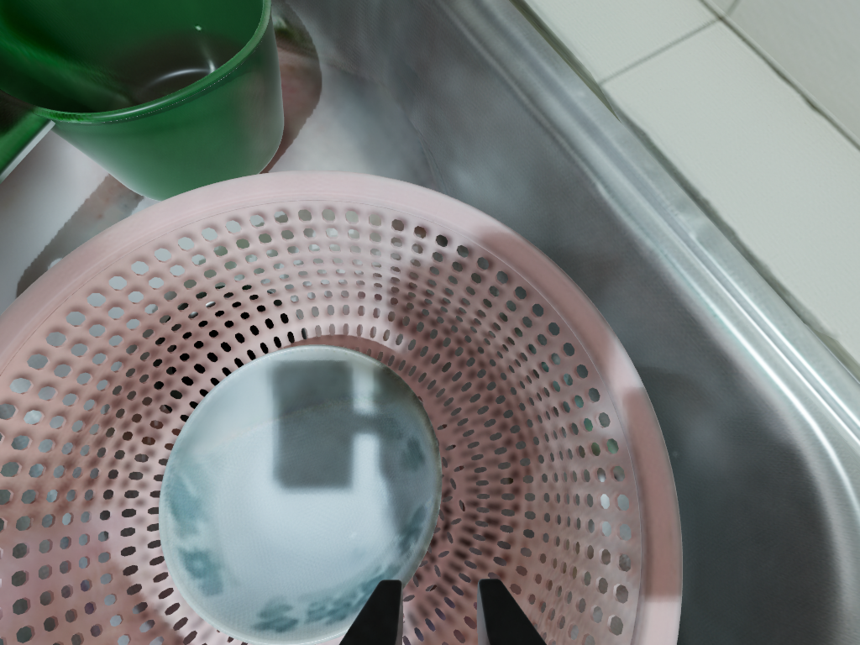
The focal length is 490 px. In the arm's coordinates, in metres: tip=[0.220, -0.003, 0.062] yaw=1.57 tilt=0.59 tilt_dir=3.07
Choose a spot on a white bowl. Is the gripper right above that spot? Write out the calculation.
White bowl: pixel (289, 527)
Spot straight below the gripper: (418, 530)
Offset right in the image: about -0.067 m
Offset up in the image: about 0.000 m
Image right, in the arm's axes = (cos(yaw), sin(yaw)) = (cos(1.57), sin(1.57)) = (0.001, 1.000)
Image up, in the arm's axes = (-sin(yaw), cos(yaw)) = (-1.000, 0.001)
Move = offset right * image right + offset up * image up = -0.067 * (0.001, 1.000) + 0.000 * (-1.000, 0.001) = (0.000, -0.067) m
New position = tip + move = (0.220, -0.003) + (0.000, -0.067) = (0.220, -0.070) m
Length of the move = sqrt(0.000^2 + (-0.067)^2) = 0.067 m
Lined up (within 0.02 m)? 0.067 >= 0.02, so no
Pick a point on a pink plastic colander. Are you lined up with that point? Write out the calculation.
Pink plastic colander: pixel (634, 417)
Spot straight below the gripper: (418, 530)
Offset right in the image: about 0.082 m
Offset up in the image: about 0.045 m
Image right, in the arm's axes = (cos(yaw), sin(yaw)) = (cos(1.57), sin(1.57)) = (0.001, 1.000)
Image up, in the arm's axes = (-sin(yaw), cos(yaw)) = (-1.000, 0.001)
Move = offset right * image right + offset up * image up = 0.082 * (0.001, 1.000) + 0.045 * (-1.000, 0.001) = (-0.045, 0.082) m
New position = tip + move = (0.220, -0.003) + (-0.045, 0.082) = (0.175, 0.079) m
Length of the move = sqrt((-0.045)^2 + 0.082^2) = 0.094 m
Lined up (within 0.02 m)? 0.094 >= 0.02, so no
